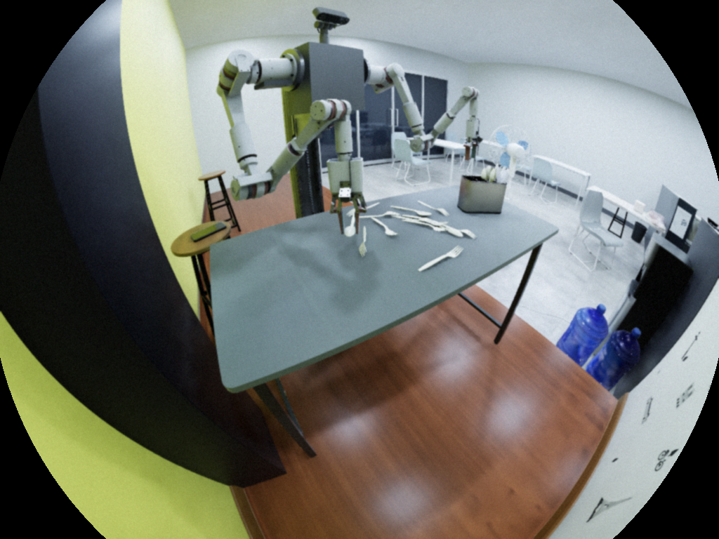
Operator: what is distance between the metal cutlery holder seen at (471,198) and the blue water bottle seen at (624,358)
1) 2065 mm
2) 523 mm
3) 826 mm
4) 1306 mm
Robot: 4
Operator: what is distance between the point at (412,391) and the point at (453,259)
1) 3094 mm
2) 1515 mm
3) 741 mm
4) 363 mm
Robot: 3
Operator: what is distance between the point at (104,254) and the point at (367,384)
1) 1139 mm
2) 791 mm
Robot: 1
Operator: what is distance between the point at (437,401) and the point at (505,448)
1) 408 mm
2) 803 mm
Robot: 1
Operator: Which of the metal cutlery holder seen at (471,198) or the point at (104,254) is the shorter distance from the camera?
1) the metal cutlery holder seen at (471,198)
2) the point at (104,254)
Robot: 2
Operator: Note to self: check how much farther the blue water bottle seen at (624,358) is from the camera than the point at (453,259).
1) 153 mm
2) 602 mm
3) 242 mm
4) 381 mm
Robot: 1
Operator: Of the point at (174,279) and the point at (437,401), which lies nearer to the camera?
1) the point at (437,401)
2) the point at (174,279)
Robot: 2
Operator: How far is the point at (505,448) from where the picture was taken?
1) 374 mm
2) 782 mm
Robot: 2
